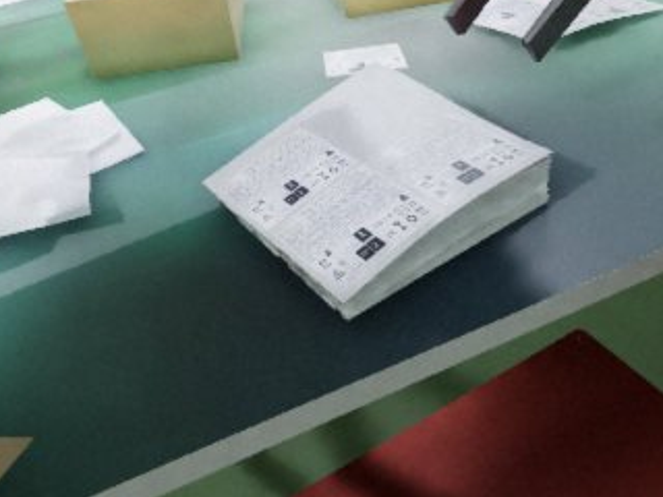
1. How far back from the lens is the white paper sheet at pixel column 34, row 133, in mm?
445 mm
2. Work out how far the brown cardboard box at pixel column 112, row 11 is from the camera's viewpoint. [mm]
509 mm
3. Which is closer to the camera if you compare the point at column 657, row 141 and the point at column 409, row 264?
the point at column 409, row 264
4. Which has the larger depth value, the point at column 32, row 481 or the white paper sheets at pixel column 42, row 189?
the white paper sheets at pixel column 42, row 189
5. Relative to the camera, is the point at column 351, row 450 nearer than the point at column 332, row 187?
nope
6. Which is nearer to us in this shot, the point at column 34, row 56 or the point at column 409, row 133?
the point at column 409, row 133
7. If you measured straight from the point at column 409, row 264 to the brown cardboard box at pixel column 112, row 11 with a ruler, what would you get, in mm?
446 mm
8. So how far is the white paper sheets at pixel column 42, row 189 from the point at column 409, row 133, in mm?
282 mm
